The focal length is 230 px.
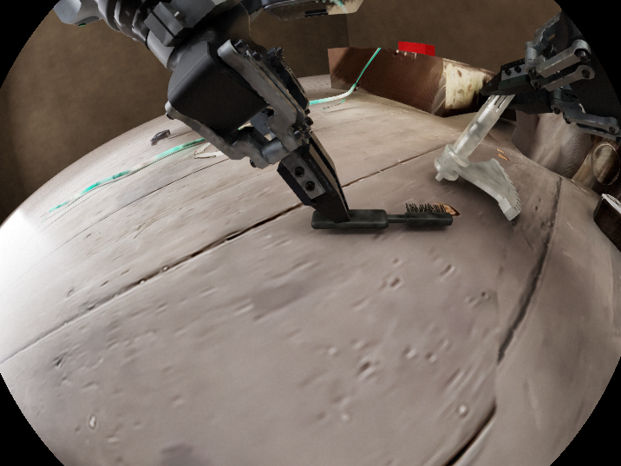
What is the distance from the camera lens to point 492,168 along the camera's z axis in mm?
179

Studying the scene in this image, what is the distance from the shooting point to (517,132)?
0.883 ft

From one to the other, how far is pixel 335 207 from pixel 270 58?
3.86 inches

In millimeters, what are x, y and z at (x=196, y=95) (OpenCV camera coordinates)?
(-40, -48, 64)

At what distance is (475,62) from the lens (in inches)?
41.24

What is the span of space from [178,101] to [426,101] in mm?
519

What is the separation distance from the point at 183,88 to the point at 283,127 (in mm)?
43

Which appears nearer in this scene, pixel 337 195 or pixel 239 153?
pixel 239 153

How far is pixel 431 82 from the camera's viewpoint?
369 mm

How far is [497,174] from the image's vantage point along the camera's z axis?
173 millimetres

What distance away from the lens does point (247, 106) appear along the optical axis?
8.0 cm

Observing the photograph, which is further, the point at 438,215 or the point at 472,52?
the point at 472,52

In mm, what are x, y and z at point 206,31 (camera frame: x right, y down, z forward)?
(-41, -81, 62)

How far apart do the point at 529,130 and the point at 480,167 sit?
20.0 cm

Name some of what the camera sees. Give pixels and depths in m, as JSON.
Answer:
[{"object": "small dark grey brush", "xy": [381, 219], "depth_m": 0.147}, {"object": "brown storage box", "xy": [381, 72], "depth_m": 0.450}, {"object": "grey toothed gear shaft", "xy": [471, 171], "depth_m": 0.176}]

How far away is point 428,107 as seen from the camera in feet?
1.358

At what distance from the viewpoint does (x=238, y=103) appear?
0.076 metres

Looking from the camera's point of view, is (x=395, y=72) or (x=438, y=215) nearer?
(x=438, y=215)
